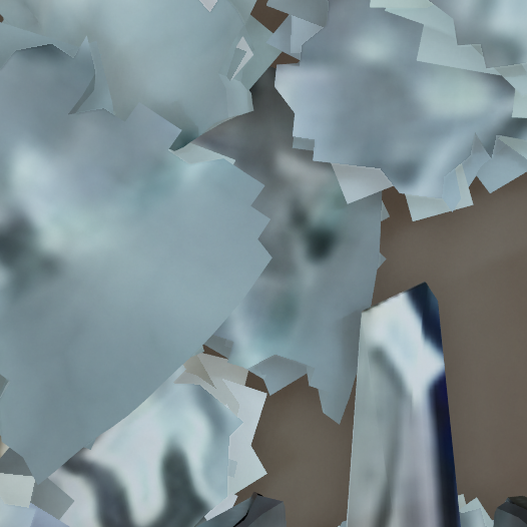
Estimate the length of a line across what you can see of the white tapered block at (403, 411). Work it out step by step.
Physical size: about 1.7 cm
Edges: (354, 411), (448, 411)
Apparent size = 448 - 354 = 94 px
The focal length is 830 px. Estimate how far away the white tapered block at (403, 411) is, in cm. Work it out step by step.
Depth = focal length * physical size / apparent size = 830 * 1.7 / 94 = 15.0 cm
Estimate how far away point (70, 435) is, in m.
0.132
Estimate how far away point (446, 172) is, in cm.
15.0
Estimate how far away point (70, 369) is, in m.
0.131
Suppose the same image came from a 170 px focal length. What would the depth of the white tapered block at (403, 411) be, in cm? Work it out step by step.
Depth = focal length * physical size / apparent size = 170 * 1.7 / 94 = 3.1 cm
